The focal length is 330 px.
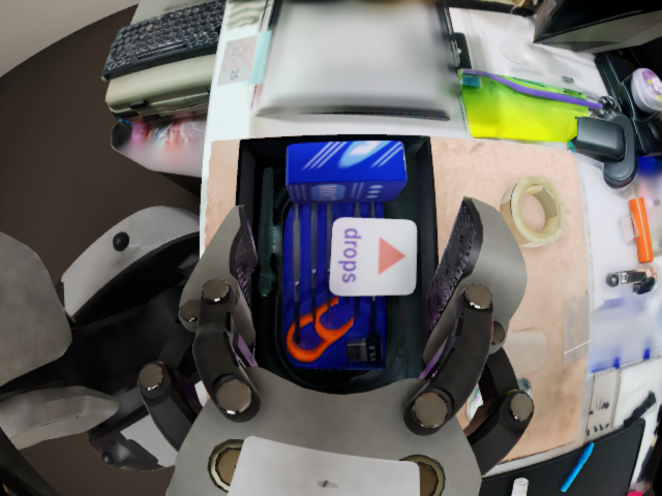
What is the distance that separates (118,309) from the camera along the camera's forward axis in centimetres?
74.2

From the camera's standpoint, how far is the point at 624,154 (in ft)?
0.745

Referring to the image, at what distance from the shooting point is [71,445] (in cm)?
95.8

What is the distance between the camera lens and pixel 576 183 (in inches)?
9.63

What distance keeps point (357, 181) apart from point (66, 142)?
5.426ft

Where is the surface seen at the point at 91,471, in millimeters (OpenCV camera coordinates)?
(-1087, 1016, 940)

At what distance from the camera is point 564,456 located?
214mm

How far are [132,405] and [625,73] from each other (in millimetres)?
1251

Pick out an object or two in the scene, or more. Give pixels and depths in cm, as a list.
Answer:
- dark grey-green screwdriver [272,251]: 20.0 cm
- banknote [240,69]: 27.8 cm
- small blue box [384,176]: 17.2 cm
- keyboard [159,47]: 46.4 cm

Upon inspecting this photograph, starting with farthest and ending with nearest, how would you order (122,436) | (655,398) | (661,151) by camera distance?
(122,436) → (661,151) → (655,398)

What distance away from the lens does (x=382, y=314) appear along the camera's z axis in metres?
0.205

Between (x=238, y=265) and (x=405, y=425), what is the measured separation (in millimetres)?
73

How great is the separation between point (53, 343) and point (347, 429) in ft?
1.064

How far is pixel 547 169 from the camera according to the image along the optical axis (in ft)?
0.812

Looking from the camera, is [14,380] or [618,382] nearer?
[14,380]

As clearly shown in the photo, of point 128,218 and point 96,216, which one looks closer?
point 128,218

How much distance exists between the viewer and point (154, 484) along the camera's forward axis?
92.7cm

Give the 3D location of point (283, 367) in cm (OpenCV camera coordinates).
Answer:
(-3.0, 7.5, 19.4)
